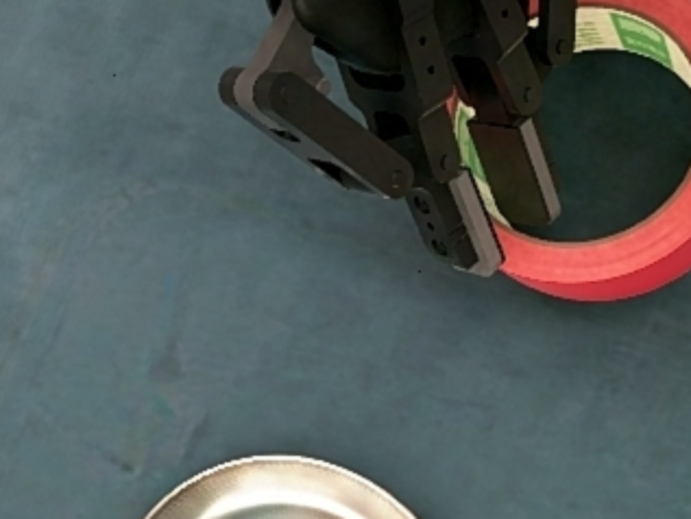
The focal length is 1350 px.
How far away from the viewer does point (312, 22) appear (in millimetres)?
365

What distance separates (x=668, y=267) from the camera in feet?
1.429

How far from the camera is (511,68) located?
410mm

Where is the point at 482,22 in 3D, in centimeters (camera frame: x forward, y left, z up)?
(39.7, -3.9, 6.8)

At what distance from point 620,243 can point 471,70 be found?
0.228ft

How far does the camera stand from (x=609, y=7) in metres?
0.435

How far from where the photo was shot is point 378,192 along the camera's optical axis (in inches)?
15.36

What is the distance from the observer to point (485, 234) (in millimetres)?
418

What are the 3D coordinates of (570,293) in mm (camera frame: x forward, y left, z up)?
(452, -73, -11)

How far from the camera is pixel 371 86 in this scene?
0.401 metres

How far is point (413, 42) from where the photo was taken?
0.378 metres

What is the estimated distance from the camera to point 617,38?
465mm

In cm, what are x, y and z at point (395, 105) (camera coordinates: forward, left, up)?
(39.4, -1.4, 4.4)
